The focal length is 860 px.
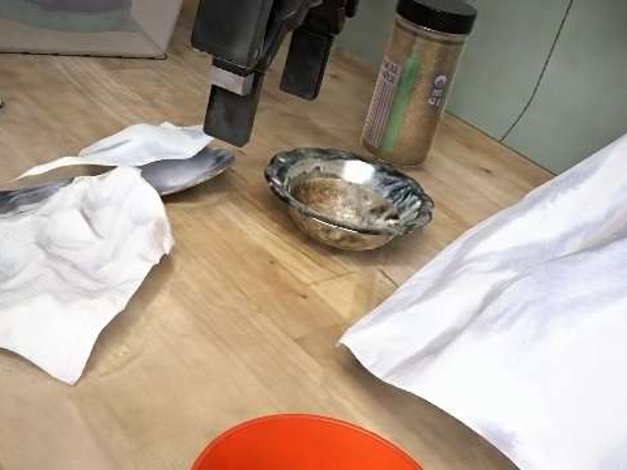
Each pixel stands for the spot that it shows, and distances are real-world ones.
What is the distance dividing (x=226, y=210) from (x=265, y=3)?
13.8 centimetres

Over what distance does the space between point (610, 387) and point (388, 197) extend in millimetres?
222

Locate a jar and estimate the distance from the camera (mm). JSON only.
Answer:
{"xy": [417, 114], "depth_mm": 539}

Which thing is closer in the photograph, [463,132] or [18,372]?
[18,372]

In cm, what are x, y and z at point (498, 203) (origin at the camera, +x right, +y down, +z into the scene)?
(11.8, -2.0, 54.7)

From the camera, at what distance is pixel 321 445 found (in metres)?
0.264

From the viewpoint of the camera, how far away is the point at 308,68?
0.472m

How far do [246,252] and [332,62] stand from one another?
0.332 metres

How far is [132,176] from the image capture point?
0.408 metres

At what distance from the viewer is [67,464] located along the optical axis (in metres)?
0.284

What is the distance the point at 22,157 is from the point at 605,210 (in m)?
0.292

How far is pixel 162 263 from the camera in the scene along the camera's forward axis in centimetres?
39.9

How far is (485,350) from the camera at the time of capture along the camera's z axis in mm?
284

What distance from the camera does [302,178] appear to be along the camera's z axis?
468 mm

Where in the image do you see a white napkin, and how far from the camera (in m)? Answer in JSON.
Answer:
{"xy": [50, 248], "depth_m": 0.383}

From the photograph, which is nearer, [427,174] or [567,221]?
[567,221]

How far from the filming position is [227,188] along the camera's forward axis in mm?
478

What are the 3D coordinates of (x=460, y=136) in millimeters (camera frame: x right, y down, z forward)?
(109, -73, 635)

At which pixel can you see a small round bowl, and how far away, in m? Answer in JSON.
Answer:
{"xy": [331, 213], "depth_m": 0.475}

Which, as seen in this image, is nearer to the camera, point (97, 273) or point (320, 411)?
point (320, 411)
